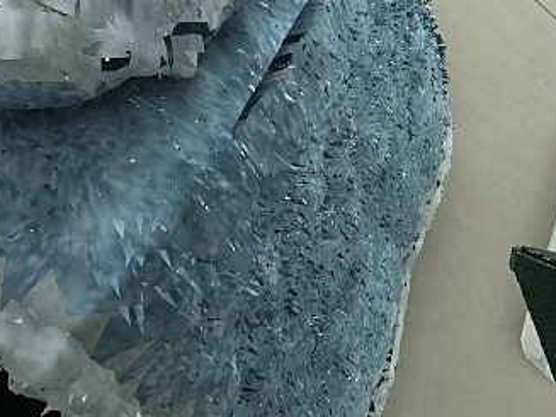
Question: Say the depth of the blue towel at pixel (x=5, y=116). Use m.
Answer: 0.05

Question: Judge whether pixel (x=364, y=26) lies more than 0.07 m away from the camera. Yes or no?
Answer: Yes.

Question: Please tell me the depth of pixel (x=529, y=199) as seen from the camera. Use m.
Answer: 0.20

Question: For the log: distance between pixel (x=544, y=154) and the blue towel at pixel (x=5, y=116) (m)?
Answer: 0.22

Question: Give the depth of pixel (x=204, y=404) relative to the camera. Use m.
Answer: 0.07

Question: Which is nearest the camera out of pixel (x=388, y=341) and pixel (x=546, y=152)?
Answer: pixel (x=388, y=341)

Question: What is the distance between the camera and pixel (x=544, y=154) (m)?
Answer: 0.21

Question: For this image, is pixel (x=505, y=0) less than 0.5 m away from the camera? Yes or no?
Answer: Yes.

